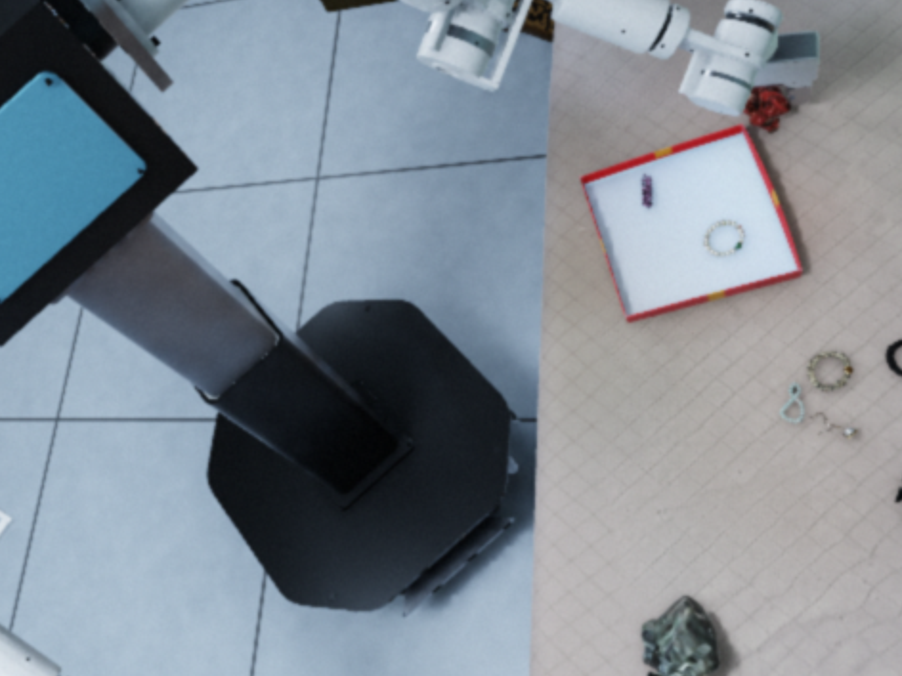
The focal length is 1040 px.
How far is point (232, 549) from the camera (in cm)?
217.5
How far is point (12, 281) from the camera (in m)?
1.040
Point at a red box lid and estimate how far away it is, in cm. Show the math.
Location: (690, 199)
Opposite edges: (606, 253), (777, 198)
Span in the image = √((777 - 606)² + (253 - 198)²) = 180 px
Physical span ≈ 26.8 cm
Distance = focal length × physical span / span in the image = 1040 × 26.8 / 180 = 154.8 cm
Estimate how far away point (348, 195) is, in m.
2.435
